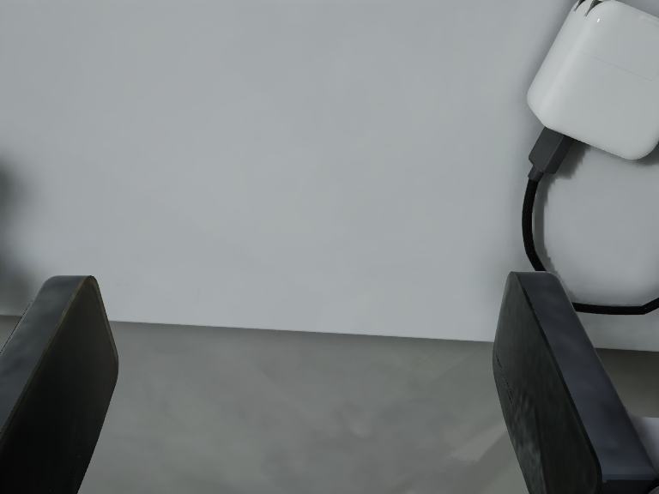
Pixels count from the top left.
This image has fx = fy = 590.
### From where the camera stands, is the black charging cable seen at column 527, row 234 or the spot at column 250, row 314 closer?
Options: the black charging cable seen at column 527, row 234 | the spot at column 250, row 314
the black charging cable seen at column 527, row 234

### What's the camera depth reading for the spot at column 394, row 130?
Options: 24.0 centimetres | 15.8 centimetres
24.0 centimetres

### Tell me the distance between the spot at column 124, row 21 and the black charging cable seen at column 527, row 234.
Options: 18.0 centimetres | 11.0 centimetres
18.0 centimetres

